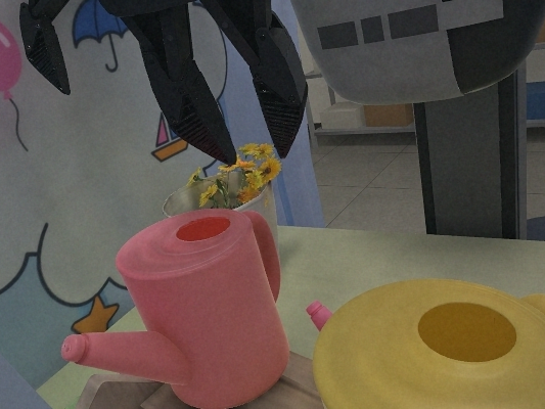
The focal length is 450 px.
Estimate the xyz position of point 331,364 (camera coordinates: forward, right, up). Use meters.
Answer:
(0.177, 0.023, -0.063)

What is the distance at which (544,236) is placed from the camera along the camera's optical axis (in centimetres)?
112.4

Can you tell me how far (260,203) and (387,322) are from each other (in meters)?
0.431

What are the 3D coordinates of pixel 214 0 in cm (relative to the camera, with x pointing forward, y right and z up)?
(23.8, -3.1, 10.8)

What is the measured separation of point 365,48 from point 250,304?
0.302 metres

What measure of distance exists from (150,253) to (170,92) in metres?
0.108

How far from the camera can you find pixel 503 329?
19.9 cm

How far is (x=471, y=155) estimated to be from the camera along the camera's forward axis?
68.6cm

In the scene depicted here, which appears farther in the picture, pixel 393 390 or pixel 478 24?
pixel 478 24

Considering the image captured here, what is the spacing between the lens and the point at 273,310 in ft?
1.076

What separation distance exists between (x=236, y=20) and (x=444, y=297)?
18.1cm

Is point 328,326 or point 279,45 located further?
point 279,45

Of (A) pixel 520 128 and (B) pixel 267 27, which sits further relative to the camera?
(A) pixel 520 128

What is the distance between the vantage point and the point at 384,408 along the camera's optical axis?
0.154 meters

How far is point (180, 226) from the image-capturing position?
0.335 metres

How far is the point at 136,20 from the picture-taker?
0.261m

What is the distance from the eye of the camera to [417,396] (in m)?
0.155
